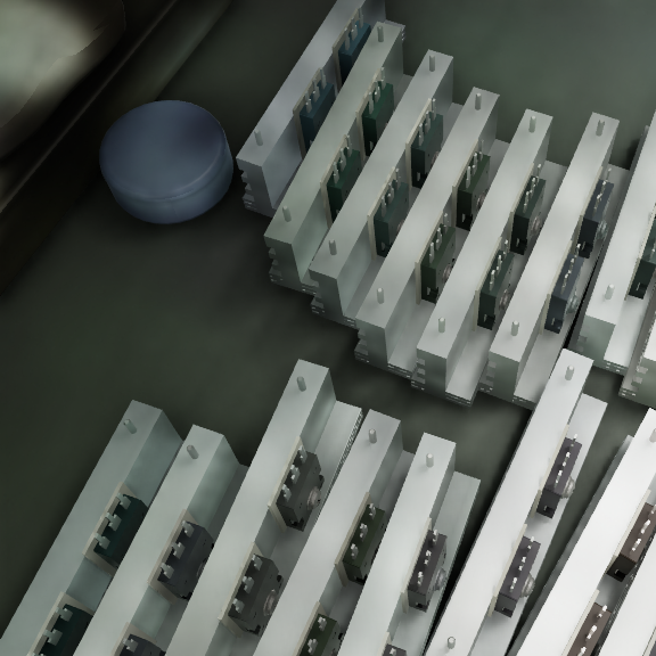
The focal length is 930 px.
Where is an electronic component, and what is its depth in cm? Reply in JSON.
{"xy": [508, 580], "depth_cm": 22.9}
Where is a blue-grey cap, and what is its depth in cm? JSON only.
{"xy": [190, 147], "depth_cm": 30.5}
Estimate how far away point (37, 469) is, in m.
0.271
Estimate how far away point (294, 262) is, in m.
0.284
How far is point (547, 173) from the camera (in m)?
0.314
